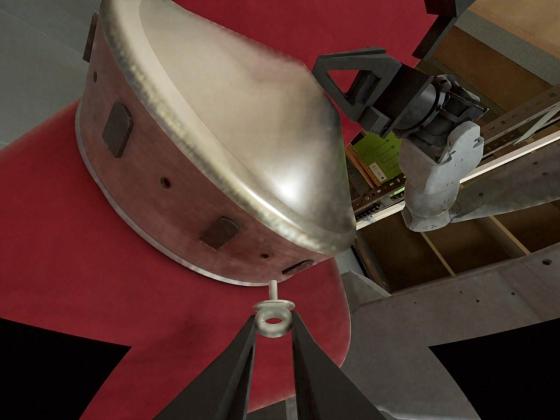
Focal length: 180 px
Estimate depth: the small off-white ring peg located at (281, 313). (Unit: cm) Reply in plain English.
Measured from the camera, the small off-white ring peg located at (281, 313) is 11 centimetres away.
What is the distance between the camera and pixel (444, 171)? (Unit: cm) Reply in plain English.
The camera is separated from pixel (444, 171) by 30 centimetres.
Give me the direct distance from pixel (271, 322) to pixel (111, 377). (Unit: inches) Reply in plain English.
Between pixel (271, 322) and pixel (111, 377), the distance is 5 inches.
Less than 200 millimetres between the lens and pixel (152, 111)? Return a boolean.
True
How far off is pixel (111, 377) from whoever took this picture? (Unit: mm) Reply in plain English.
The distance from the camera to pixel (111, 377) is 96 millimetres.
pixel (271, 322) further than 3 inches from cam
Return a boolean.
True
